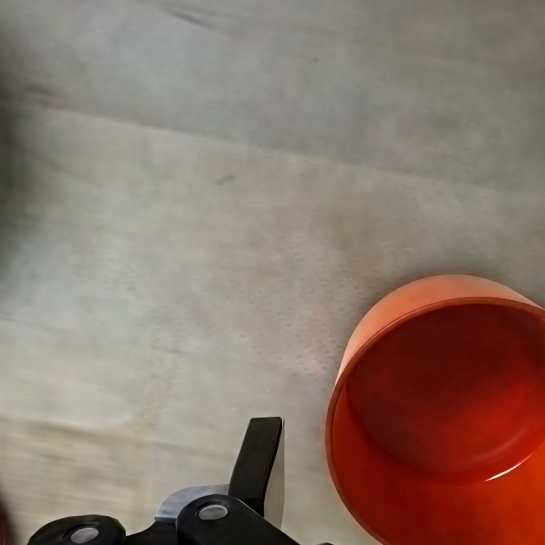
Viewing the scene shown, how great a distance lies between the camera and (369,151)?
0.208 m

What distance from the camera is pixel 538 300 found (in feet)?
0.693

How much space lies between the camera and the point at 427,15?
0.655 ft

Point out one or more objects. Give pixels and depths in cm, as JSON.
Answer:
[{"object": "orange cup", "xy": [443, 410], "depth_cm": 20.9}]

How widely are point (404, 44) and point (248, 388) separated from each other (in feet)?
0.371

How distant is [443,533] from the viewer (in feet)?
0.617

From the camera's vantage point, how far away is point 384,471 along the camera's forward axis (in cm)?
20.8

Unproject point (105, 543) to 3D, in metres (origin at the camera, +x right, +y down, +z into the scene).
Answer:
(-0.024, 0.039, 0.100)

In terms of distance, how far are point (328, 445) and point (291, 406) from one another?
0.054 metres

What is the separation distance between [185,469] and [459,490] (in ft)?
0.294

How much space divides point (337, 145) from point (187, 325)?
2.84 inches

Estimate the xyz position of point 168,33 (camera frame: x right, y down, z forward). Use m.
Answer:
(-0.029, -0.067, 0.208)

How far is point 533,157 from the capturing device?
0.203m

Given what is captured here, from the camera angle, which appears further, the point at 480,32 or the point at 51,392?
the point at 51,392

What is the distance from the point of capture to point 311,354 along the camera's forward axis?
22.2 centimetres

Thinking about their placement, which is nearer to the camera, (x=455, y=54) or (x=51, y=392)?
(x=455, y=54)

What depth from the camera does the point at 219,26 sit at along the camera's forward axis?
0.677 feet
